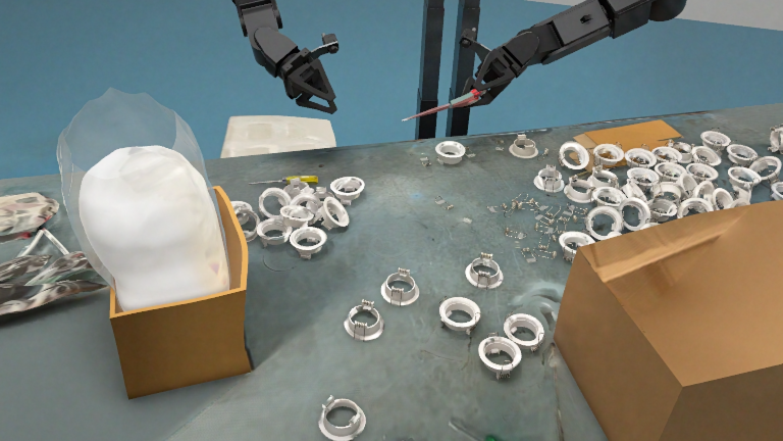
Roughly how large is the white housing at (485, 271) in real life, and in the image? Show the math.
Physical size ≈ 5.6 cm
Edges: (468, 280), (497, 265)
Apparent size = √((497 - 468)² + (280 - 265)²) = 33 px
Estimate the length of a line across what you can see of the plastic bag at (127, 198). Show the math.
Physical size ≈ 17.3 cm
Edges: (67, 213), (208, 179)
Apparent size = √((208 - 67)² + (213 - 179)²) = 145 px
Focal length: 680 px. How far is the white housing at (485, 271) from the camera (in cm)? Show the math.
Distance = focal length × physical size / apparent size = 680 × 5.6 / 33 = 115.4 cm
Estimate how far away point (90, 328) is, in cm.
101.2
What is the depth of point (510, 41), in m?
1.342
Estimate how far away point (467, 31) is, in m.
1.350
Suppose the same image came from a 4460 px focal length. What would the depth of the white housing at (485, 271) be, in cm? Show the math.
Distance = focal length × physical size / apparent size = 4460 × 5.6 / 33 = 756.8 cm
